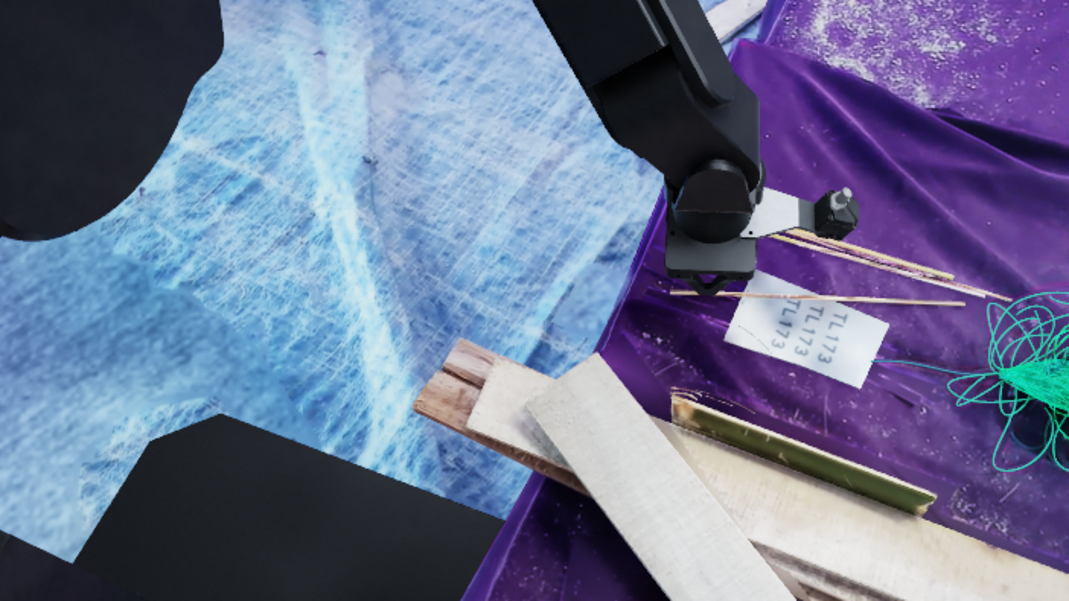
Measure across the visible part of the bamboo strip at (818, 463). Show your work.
True size ~ 20.5 cm
Opposite edges: (671, 405), (928, 507)
Size in pixels = sqrt((928 - 671)**2 + (507 - 405)**2) = 277 px
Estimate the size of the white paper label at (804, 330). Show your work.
True size ~ 12.0 cm
Opposite edges: (738, 307), (875, 355)
Size in pixels = sqrt((875 - 738)**2 + (355 - 307)**2) = 145 px
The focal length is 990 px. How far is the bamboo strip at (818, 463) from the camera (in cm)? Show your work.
Depth = focal length * true size / size in pixels = 990 * 20.5 / 277 = 73.3 cm
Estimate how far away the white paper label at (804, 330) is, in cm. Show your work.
Depth = focal length * true size / size in pixels = 990 * 12.0 / 145 = 81.9 cm
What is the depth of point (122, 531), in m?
1.129
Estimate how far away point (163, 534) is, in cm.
112.6
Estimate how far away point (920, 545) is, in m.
0.725
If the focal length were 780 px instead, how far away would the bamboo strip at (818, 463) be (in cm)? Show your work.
Depth = focal length * true size / size in pixels = 780 * 20.5 / 277 = 57.7 cm
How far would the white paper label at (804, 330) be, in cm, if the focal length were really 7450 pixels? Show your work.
Depth = focal length * true size / size in pixels = 7450 * 12.0 / 145 = 616.6 cm
